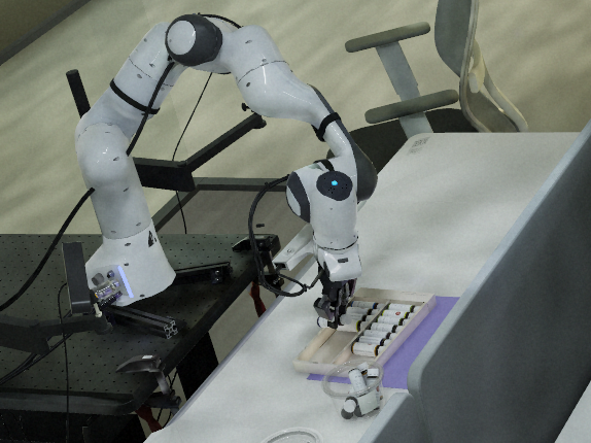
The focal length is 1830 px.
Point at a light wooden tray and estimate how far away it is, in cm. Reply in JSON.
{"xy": [313, 359], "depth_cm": 371.4}
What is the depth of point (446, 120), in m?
5.343
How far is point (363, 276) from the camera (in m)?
3.977
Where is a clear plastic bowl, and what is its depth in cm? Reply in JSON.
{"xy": [333, 386], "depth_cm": 352.2}
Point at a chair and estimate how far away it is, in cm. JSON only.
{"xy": [489, 120], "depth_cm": 509.9}
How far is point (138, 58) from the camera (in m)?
3.737
